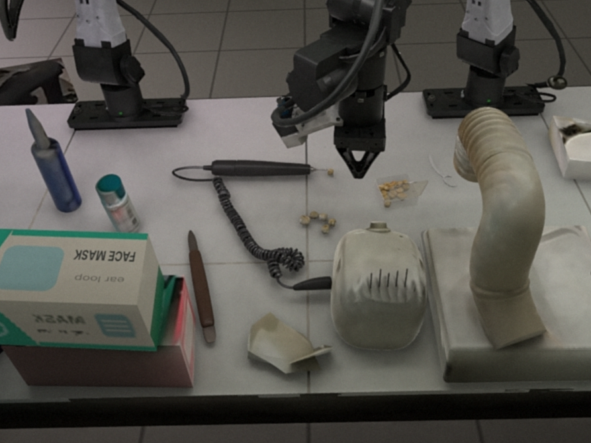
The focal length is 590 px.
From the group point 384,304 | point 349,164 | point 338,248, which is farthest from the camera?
point 349,164

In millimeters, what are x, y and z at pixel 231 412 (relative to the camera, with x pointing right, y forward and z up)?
(-74, 692, -219)

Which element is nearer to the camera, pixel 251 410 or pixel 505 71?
pixel 251 410

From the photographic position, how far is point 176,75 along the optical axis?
2594 mm

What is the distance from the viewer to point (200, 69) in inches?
103.16

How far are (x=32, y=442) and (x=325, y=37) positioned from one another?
1.257 m

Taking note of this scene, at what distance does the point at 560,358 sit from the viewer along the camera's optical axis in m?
0.618

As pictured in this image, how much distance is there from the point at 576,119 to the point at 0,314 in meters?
0.849

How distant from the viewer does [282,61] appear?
2637 millimetres

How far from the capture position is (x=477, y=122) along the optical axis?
0.650 m

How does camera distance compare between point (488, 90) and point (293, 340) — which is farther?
point (488, 90)

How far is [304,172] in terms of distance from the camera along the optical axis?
90.5 cm

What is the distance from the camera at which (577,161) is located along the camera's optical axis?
0.860m

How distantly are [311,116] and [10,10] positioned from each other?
34.9 centimetres

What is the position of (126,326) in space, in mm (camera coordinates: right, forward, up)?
(-164, 580, -101)

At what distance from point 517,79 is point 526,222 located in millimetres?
2115

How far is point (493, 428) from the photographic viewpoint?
1.407 m
